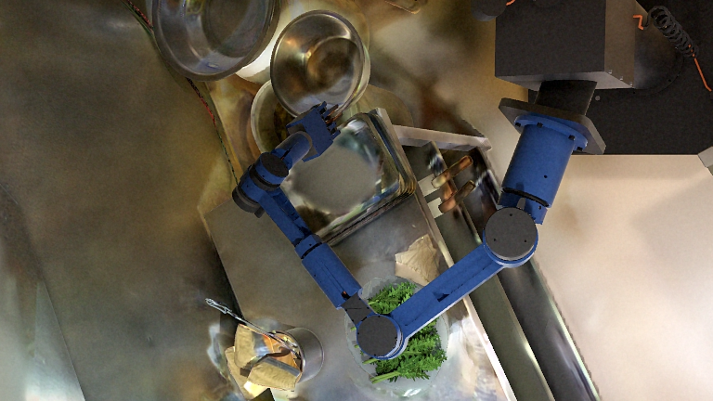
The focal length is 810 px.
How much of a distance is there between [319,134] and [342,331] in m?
0.61

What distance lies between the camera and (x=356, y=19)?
2776 mm

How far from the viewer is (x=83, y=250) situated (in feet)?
6.25

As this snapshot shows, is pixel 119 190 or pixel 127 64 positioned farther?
pixel 127 64

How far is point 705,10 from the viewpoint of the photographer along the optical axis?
199.3cm

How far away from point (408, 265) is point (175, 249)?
2.145ft

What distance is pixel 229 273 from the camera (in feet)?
7.18

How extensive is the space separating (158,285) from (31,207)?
37.6cm

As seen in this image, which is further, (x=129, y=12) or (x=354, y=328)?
(x=129, y=12)

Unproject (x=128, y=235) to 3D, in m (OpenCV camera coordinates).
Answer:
(-0.577, 0.088, 2.045)

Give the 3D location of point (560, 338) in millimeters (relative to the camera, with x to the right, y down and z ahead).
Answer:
(609, 412, 2416)

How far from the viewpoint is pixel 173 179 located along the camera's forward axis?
227.8 cm

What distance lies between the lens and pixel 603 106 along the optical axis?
211.6cm

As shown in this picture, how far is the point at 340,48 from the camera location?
180.8 centimetres

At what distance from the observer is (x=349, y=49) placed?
1796 mm

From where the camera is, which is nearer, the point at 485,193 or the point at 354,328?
the point at 354,328

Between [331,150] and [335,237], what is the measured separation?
20.9 cm
